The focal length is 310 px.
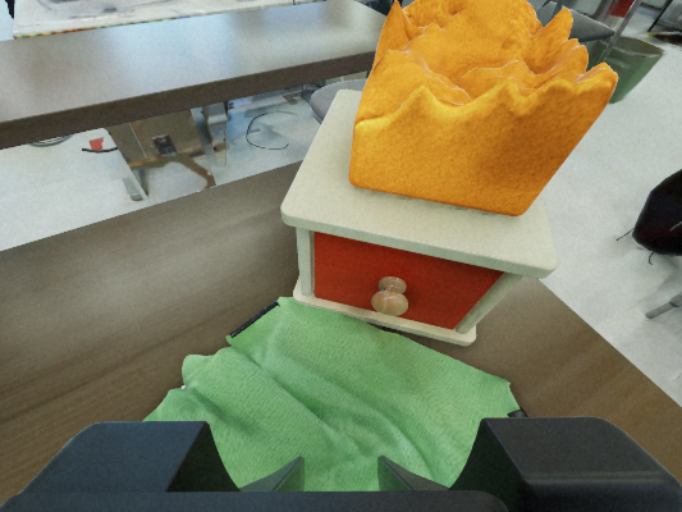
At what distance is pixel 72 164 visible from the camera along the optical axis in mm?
1362

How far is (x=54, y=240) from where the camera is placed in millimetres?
278

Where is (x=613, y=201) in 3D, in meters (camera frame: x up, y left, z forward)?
(0.251, -1.262, 1.474)

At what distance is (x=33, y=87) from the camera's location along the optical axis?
0.650 ft

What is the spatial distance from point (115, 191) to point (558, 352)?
62.31 inches

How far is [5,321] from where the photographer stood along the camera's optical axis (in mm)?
229

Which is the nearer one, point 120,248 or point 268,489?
point 268,489

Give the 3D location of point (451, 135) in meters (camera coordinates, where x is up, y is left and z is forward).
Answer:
(0.056, -0.050, 0.143)

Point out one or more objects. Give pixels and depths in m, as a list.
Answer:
- wooden box [435, 266]: 0.185 m

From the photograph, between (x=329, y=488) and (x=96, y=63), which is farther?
(x=96, y=63)

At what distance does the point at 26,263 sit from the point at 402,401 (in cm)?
33.9

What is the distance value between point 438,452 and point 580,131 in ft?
0.631

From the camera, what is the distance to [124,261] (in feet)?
0.883

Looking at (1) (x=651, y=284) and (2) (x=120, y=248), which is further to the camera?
(1) (x=651, y=284)

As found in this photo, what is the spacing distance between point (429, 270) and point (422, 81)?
0.102m

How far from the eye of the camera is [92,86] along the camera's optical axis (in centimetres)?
20.3

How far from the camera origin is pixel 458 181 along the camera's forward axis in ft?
0.529

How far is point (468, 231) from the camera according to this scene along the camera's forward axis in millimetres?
168
